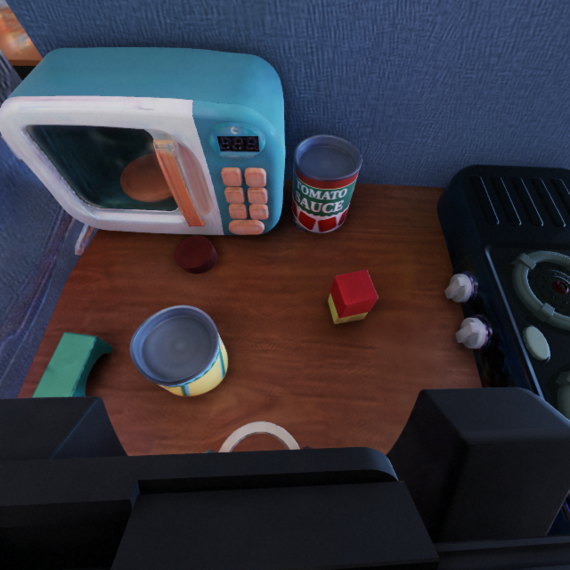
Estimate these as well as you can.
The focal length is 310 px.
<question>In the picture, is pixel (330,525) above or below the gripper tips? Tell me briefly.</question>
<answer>Pixel (330,525) appears below the gripper tips in the picture.</answer>
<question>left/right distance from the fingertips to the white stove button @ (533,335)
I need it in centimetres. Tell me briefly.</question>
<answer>About 23.5 cm to the right.</answer>
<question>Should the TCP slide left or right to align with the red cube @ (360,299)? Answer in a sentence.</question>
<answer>The answer is right.</answer>
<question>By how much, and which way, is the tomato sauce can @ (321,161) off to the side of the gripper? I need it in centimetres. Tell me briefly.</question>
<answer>Best guess: 7.0 cm to the right.</answer>
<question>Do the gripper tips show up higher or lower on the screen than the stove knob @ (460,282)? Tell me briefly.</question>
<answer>The gripper tips are lower in the picture.</answer>
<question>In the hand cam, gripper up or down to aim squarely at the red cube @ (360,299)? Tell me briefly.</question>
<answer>Up, as the camera sees it.</answer>
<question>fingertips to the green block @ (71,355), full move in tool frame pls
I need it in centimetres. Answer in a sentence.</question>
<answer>In the tool frame, the offset from the fingertips to the green block @ (71,355) is 15.4 cm to the left, 2.2 cm down and 12.8 cm forward.</answer>
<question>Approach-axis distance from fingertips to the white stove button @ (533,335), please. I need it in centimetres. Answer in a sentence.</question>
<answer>The white stove button @ (533,335) is 10.7 cm ahead.</answer>
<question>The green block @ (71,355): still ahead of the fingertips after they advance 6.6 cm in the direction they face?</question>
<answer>yes</answer>
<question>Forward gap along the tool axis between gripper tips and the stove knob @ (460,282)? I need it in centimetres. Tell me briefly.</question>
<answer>Roughly 16.3 cm ahead of the tips.</answer>
